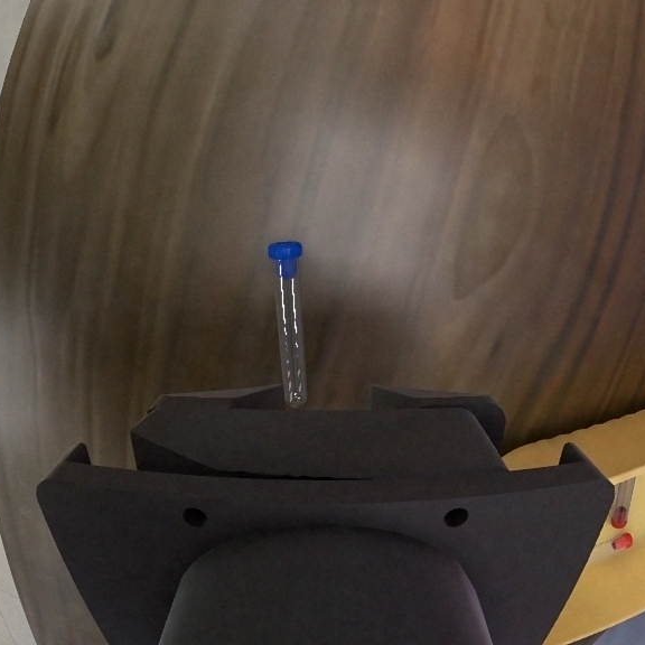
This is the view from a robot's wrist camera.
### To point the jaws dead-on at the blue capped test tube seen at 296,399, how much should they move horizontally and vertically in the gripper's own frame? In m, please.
left 0.014 m / down 0.018 m

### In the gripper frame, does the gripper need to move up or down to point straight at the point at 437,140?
up

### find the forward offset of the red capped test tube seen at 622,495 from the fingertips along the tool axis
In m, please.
roughly 0.042 m

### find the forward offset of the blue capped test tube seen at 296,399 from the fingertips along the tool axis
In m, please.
roughly 0.037 m

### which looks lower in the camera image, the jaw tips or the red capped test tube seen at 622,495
the red capped test tube seen at 622,495

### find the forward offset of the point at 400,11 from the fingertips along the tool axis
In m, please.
roughly 0.047 m

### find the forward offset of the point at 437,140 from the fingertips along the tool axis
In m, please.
roughly 0.048 m

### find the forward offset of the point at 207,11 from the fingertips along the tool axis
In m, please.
roughly 0.046 m

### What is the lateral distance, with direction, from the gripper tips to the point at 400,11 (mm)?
right 35 mm

